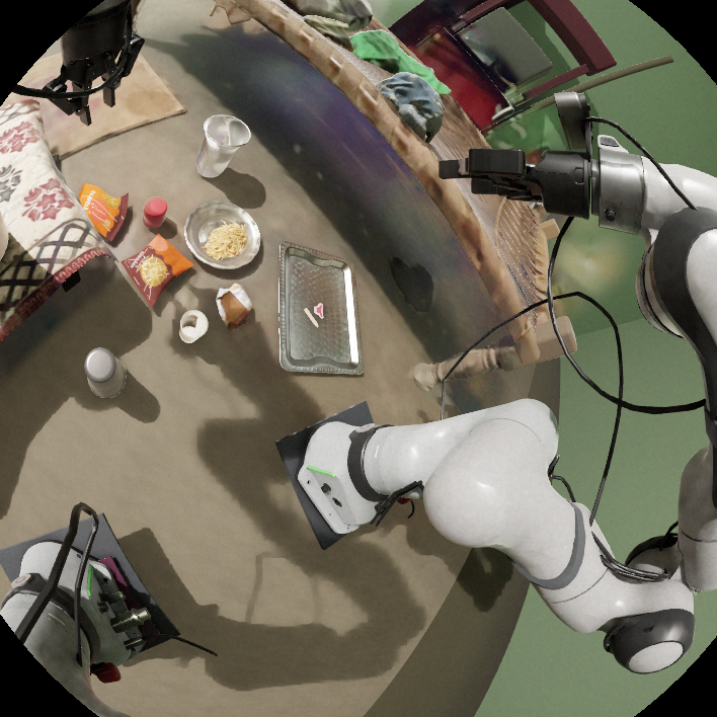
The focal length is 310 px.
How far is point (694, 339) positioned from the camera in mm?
118

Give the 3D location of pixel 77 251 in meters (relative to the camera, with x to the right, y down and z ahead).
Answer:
(-0.410, -0.155, 0.295)

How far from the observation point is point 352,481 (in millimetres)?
449

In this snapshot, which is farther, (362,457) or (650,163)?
(362,457)

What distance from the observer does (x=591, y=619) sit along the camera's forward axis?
19.3cm

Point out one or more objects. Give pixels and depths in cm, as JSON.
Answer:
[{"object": "steel snack plate", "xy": [205, 217], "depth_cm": 58.8}, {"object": "wrapped snack", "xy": [234, 316], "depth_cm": 57.8}, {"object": "blue cloth", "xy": [412, 105], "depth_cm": 43.9}, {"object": "silver steel tray", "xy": [325, 311], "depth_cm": 77.0}, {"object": "large steel tumbler", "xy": [220, 151], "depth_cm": 52.8}]

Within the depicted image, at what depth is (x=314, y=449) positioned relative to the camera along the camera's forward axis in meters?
0.521

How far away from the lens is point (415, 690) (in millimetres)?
633

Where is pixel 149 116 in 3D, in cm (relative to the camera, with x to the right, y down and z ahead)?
(-55.8, -63.6, 49.7)

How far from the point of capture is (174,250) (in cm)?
52.1

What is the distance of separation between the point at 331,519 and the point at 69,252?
2.059ft

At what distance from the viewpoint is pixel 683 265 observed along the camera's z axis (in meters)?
0.110

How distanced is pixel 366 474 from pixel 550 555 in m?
0.276

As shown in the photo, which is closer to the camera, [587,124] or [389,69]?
[587,124]

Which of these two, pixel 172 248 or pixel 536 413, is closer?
pixel 536 413

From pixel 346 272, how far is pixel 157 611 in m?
0.886

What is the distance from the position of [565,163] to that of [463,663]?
167.5 centimetres

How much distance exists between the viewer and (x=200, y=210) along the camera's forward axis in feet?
1.856
